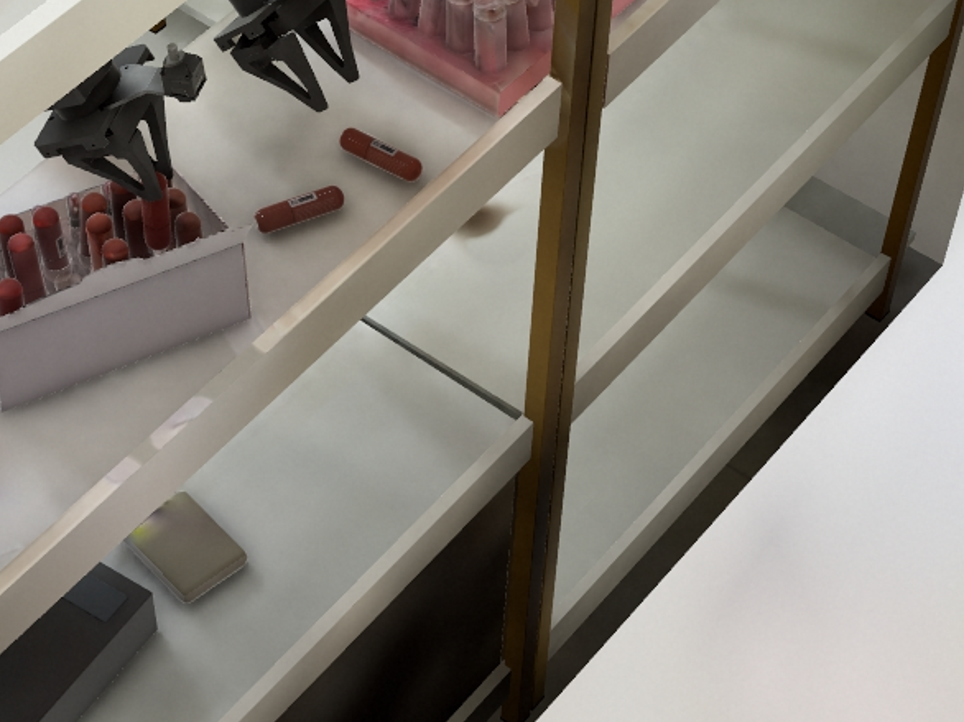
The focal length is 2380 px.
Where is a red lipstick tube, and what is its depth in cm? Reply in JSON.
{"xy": [351, 137], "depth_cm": 204.7}
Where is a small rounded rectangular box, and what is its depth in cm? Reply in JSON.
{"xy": [188, 568], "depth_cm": 233.8}
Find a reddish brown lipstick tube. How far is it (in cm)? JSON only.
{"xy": [334, 196], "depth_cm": 200.4}
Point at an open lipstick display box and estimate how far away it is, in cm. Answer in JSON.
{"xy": [201, 286], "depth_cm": 188.4}
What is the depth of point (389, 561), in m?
2.310
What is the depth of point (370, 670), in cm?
246.1
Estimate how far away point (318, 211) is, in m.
2.002
